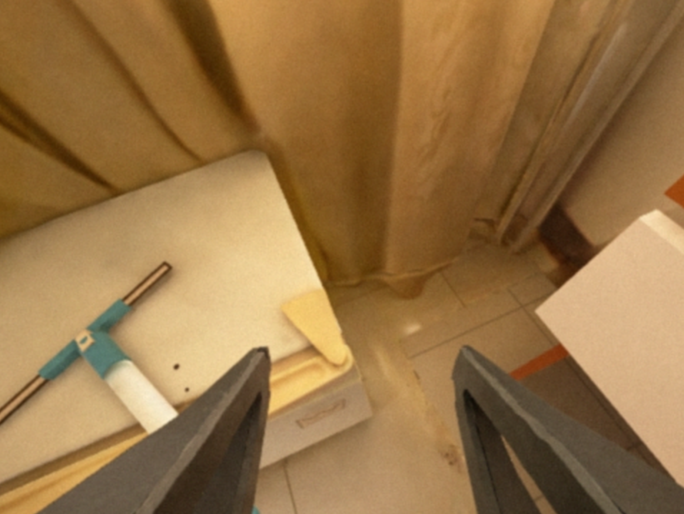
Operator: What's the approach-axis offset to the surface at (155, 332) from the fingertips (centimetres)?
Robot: Moving straight along its axis, the tool tip reaches the level of the surface at (155, 332) after 19.1 centimetres.
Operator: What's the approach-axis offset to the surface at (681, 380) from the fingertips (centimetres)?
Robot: Moving straight along its axis, the tool tip reaches the level of the surface at (681, 380) after 5.2 centimetres.
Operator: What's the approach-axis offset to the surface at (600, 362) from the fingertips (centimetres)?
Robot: Moving straight along its axis, the tool tip reaches the level of the surface at (600, 362) after 9.5 centimetres.
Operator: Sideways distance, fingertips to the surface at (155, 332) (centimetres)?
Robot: Seen from the wrist camera, the surface at (155, 332) is offset from the fingertips by 24.1 centimetres left.
